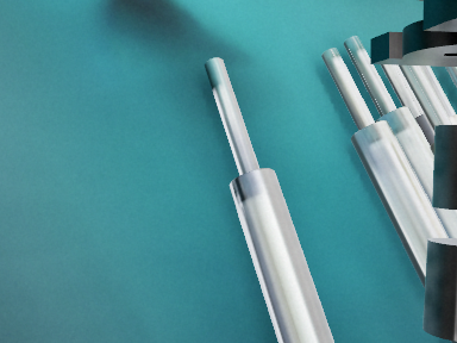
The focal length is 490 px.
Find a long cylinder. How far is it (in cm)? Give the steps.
Location: (260, 198)
Endpoints: (238, 212), (283, 197)
Apparent size = √((283 - 238)² + (212 - 197)²) = 47 px
Physical size ≈ 1.5 cm
Distance from the camera = focal length × physical size / apparent size = 490 × 1.5 / 47 = 15.6 cm
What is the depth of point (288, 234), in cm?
14.7
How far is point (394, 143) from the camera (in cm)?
18.3
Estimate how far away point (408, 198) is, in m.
0.18
